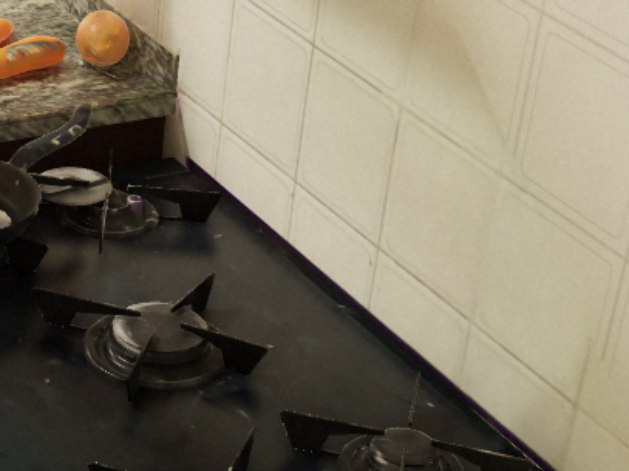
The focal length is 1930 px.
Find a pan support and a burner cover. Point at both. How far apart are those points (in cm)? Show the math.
Pan support: at (495, 467), depth ~ 165.4 cm
Burner cover: at (407, 436), depth ~ 167.6 cm
Offset in the image plane ~ 7.7 cm
Depth offset = 167.6 - 165.4 = 2.2 cm
Distance = sqrt(offset in the image plane**2 + depth offset**2) = sqrt(7.7**2 + 2.2**2) = 8.0 cm
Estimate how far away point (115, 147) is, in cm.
216.3
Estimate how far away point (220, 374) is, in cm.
178.8
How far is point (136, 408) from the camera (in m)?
1.734
